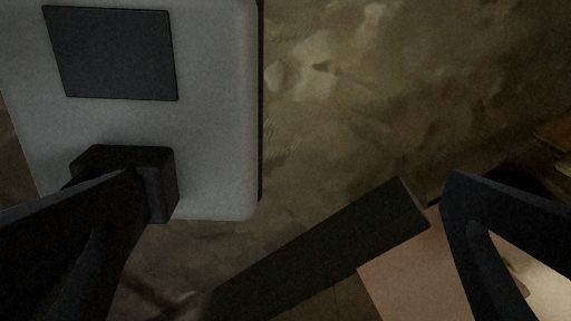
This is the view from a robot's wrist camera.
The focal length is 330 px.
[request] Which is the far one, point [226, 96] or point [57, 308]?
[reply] Point [226, 96].
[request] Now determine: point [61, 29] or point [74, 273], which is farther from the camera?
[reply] Point [61, 29].
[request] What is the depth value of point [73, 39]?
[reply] Approx. 54.1 centimeters.
